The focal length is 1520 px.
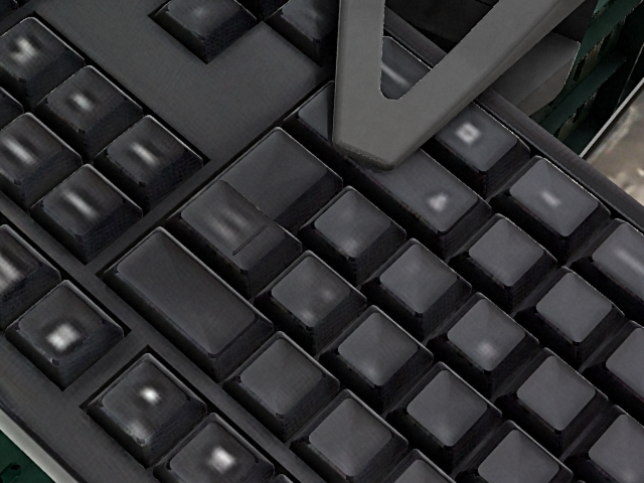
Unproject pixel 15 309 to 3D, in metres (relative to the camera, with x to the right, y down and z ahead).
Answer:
(-0.064, 0.014, 0.318)

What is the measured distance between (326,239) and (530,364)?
51 millimetres

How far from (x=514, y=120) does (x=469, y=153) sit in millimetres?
19

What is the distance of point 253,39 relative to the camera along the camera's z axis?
361mm

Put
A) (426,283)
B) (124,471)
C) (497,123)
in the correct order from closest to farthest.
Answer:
(124,471) < (426,283) < (497,123)

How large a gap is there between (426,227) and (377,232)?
0.038 feet

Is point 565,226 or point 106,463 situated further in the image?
point 565,226

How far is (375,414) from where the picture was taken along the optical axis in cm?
31.5

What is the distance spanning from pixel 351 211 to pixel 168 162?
0.042m

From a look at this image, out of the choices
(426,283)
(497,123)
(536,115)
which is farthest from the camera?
(536,115)

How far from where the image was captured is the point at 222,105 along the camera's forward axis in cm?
35.0

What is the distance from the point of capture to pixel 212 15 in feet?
1.173

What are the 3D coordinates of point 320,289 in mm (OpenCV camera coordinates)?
(0, 10, 325)

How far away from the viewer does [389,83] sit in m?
0.354

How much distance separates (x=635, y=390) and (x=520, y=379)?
2.4cm

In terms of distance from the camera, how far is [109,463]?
0.304 metres

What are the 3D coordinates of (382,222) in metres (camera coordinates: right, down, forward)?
(0.013, -0.004, 0.335)

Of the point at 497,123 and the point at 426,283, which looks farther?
the point at 497,123

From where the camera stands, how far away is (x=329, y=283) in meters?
0.326

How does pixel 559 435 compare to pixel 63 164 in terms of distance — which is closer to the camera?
pixel 559 435

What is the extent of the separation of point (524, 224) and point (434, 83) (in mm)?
38

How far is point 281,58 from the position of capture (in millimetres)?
359

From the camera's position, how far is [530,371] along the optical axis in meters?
0.321
